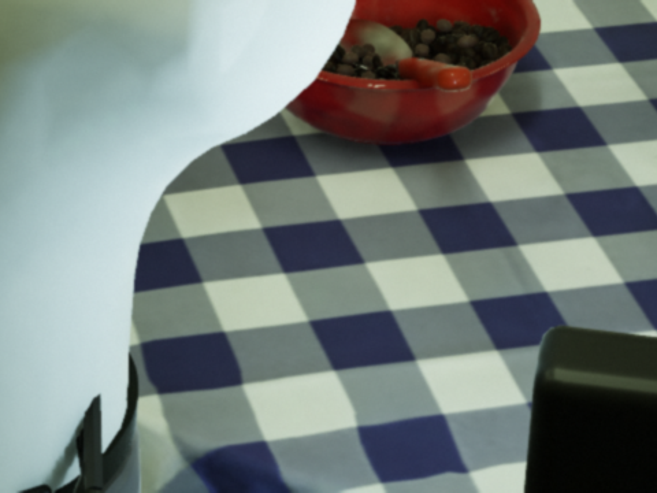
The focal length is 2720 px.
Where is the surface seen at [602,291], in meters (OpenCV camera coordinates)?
(0.133, 0.022, 1.319)

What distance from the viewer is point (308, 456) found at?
1196mm

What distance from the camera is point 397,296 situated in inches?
51.52

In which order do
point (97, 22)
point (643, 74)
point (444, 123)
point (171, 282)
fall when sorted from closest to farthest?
point (97, 22), point (171, 282), point (444, 123), point (643, 74)

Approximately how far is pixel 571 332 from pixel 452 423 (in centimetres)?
60.1

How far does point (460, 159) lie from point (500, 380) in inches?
8.00

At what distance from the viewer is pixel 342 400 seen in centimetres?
123.3

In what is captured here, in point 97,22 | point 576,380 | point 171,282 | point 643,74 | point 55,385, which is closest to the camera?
point 576,380

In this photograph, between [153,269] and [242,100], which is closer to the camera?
[242,100]

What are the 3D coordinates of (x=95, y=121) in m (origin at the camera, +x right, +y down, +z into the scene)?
(-0.062, -0.033, 0.716)

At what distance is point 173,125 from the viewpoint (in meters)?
0.715

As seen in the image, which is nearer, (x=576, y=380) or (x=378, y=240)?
(x=576, y=380)

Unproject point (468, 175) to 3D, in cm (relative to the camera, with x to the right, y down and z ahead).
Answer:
(7.3, -3.7, 140.9)

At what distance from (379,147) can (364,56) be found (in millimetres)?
76

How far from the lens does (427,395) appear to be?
1239 mm

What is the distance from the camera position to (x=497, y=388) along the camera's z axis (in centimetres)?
124.5

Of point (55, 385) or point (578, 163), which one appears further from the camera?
point (578, 163)

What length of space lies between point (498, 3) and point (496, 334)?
10.30 inches

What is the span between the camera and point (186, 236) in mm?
1349

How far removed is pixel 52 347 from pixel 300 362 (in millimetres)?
471

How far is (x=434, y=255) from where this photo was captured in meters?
1.342

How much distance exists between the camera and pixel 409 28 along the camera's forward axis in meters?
1.512

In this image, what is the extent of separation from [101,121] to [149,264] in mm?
611
